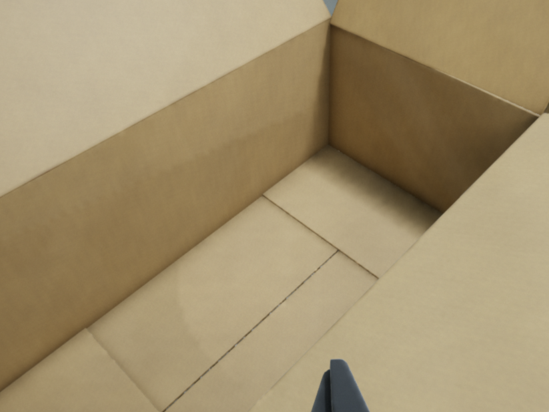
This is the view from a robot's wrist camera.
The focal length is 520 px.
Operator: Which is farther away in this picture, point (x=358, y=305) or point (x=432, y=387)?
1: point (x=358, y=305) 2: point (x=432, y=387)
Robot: 1
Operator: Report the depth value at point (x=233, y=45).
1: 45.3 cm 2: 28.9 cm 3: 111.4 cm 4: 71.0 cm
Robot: 1
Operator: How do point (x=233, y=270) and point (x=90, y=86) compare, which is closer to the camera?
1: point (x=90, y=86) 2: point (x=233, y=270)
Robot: 1
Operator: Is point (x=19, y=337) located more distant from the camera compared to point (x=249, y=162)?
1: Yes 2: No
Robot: 2
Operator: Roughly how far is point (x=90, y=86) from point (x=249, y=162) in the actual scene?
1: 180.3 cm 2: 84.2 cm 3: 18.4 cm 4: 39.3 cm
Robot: 3
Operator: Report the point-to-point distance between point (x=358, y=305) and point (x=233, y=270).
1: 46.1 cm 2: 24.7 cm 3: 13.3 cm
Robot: 2
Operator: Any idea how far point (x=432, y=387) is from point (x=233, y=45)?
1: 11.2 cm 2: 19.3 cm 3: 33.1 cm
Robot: 3
